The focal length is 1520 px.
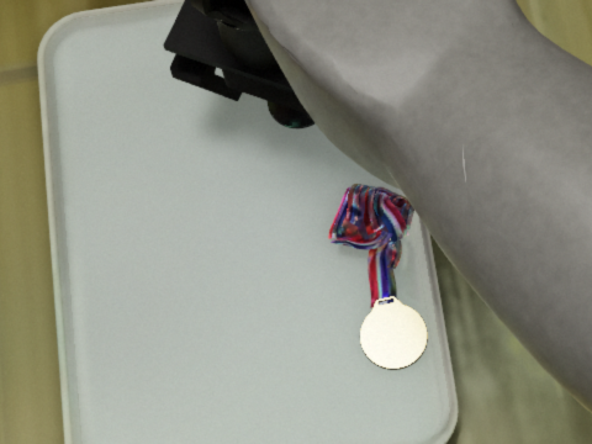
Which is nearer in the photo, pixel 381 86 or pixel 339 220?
pixel 381 86

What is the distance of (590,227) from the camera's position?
21.76 inches

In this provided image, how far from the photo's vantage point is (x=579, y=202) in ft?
1.829

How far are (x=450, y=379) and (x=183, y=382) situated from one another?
0.156 meters

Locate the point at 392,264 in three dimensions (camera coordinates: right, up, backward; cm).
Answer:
(5.7, -2.5, -89.2)

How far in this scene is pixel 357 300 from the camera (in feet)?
2.935

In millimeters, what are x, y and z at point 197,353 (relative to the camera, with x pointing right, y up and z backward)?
(-58, -77, -891)

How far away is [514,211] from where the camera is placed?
57.1 centimetres

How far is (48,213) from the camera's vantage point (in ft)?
3.021

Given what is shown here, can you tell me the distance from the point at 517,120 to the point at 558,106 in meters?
0.016

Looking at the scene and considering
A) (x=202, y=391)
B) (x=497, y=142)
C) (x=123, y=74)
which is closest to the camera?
(x=497, y=142)

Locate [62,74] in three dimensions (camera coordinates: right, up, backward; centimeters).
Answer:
(-14.9, 9.4, -96.7)

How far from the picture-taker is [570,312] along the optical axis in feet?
1.823

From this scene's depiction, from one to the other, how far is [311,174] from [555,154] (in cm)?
36.8

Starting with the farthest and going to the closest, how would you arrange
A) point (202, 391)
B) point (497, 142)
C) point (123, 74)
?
point (123, 74) > point (202, 391) > point (497, 142)

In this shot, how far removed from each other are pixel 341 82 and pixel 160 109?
13.75 inches

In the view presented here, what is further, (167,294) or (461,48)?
(167,294)

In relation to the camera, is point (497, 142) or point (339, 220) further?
point (339, 220)

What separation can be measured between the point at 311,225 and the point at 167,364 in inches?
4.74

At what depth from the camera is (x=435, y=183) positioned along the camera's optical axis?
601 millimetres

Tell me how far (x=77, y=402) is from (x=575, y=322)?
406 mm

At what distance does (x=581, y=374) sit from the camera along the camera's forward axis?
56.3cm

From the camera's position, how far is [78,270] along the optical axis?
36.09 inches
